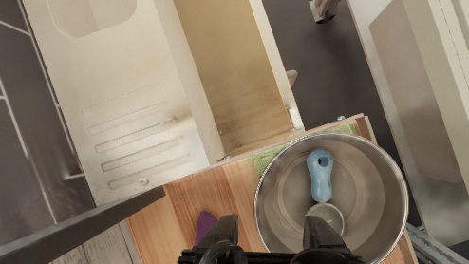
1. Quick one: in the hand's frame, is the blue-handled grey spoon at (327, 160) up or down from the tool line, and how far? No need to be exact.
4 centimeters up
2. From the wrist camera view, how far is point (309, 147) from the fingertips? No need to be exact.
9 centimeters
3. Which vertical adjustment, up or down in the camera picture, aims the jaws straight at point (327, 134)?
up
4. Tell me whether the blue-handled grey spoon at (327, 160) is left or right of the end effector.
right
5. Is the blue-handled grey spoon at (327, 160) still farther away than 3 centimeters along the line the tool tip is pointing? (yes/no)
yes
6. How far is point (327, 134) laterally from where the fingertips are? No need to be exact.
4 centimeters right
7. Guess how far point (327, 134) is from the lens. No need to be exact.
20 centimeters
